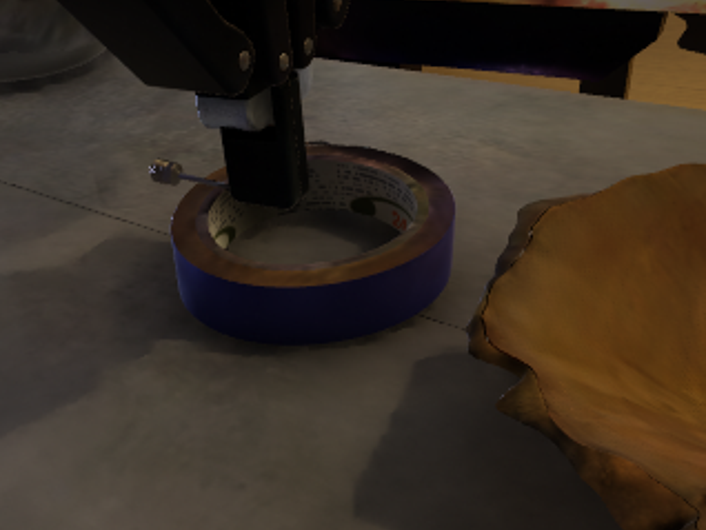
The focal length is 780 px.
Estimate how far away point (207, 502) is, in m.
0.191
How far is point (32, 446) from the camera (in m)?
0.212
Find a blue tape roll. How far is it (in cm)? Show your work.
Pixel: (287, 291)
Edge pixels: (173, 245), (452, 245)
Size in the image = 452 - 173 = 279 px
True size ~ 8.9 cm
Depth = focal length * true size / size in the image = 780 * 8.9 / 279 = 24.9 cm
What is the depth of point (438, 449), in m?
0.200
